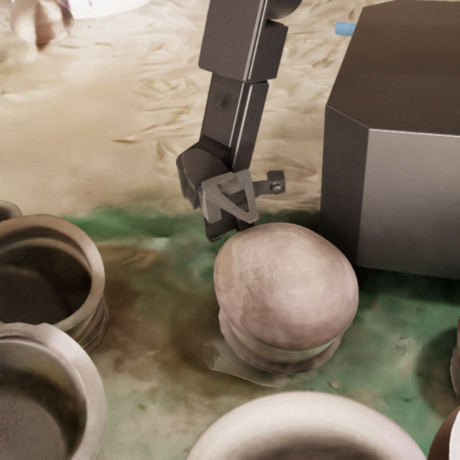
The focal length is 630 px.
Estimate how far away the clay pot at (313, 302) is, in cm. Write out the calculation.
Actual size ≈ 19.1 cm
Edges: (277, 222), (298, 373)
Size in pixels = sqrt((298 - 277)^2 + (373 - 222)^2) = 152 px
Distance from the camera = focal length * actual size / size in pixels = 630 * 19.1 / 152 = 79.2 cm
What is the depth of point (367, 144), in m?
0.768
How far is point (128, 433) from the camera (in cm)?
73.0
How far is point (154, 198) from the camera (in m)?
1.144
